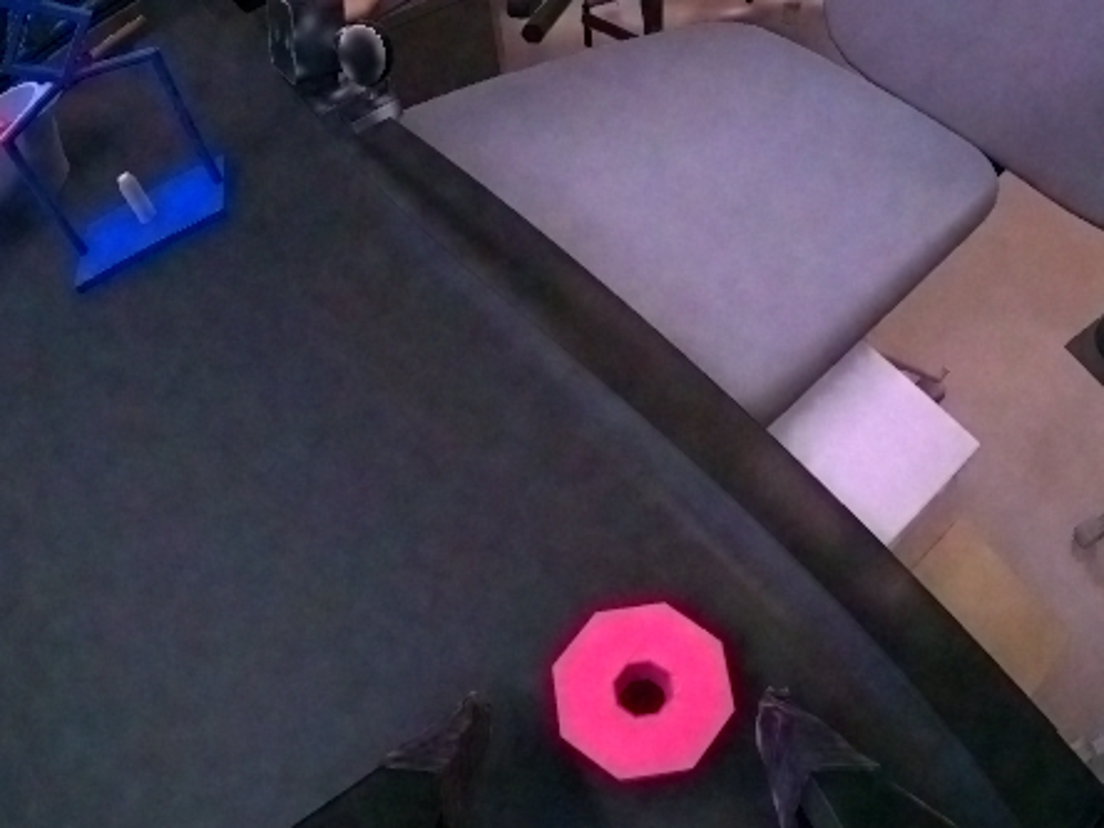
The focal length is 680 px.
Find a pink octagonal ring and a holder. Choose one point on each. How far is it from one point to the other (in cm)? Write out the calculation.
Pink octagonal ring: at (632, 749), depth ≈ 12.2 cm
Holder: at (200, 200), depth ≈ 22.5 cm
Offset across the image ≈ 24.3 cm
Depth offset = 22.5 - 12.2 = 10.3 cm
Straight-line distance = √(offset across the image² + depth offset²) = √(24.3² + 10.3²) = 26.4 cm
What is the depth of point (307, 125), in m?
0.252
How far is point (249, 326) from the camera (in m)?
0.197
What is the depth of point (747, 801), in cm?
13.3
